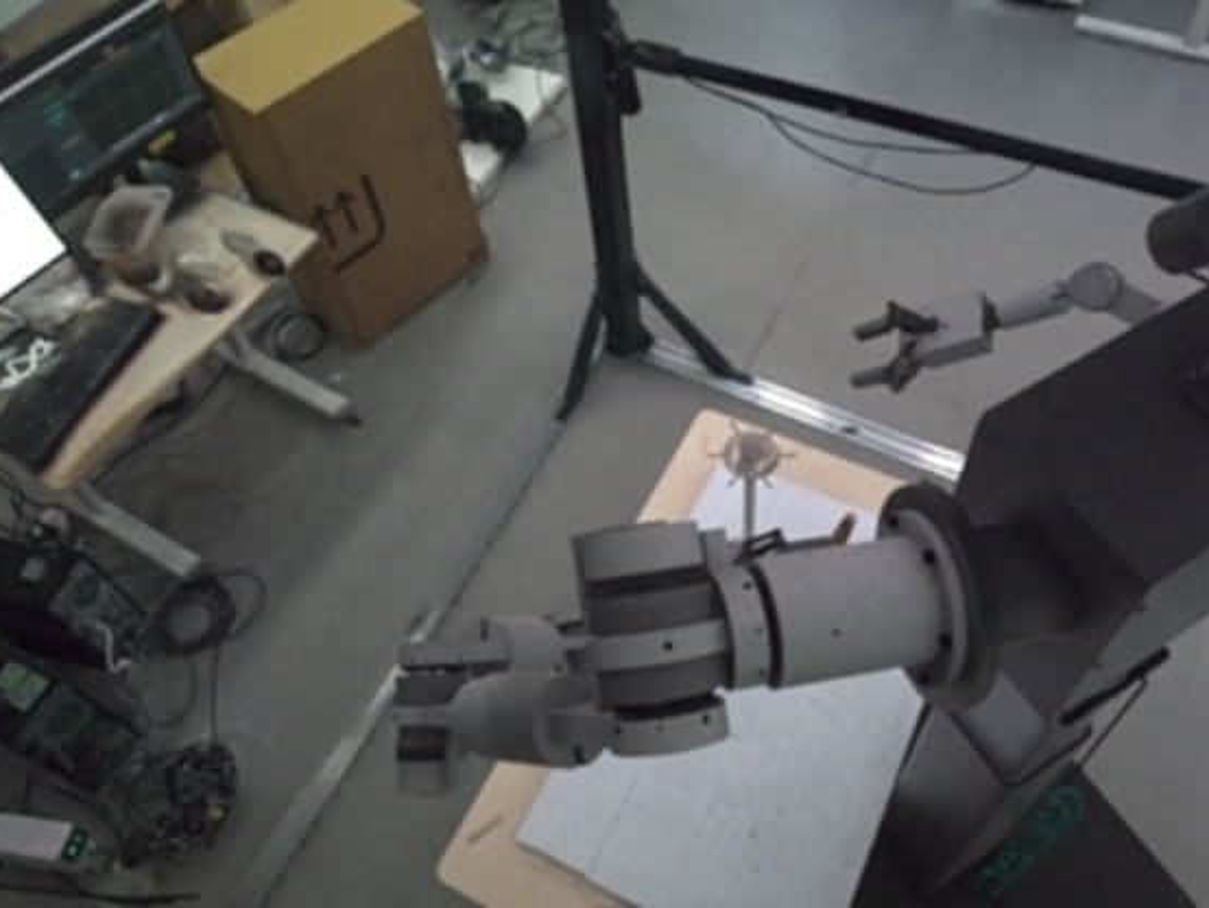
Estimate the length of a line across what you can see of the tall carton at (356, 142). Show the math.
True size ≈ 86.7 cm
Edge pixels: (288, 7), (432, 294)
Size in pixels = √((432 − 288)² + (294 − 7)²) = 321 px
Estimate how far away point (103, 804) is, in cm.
228.8
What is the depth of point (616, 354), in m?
2.911
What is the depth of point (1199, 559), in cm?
66.9
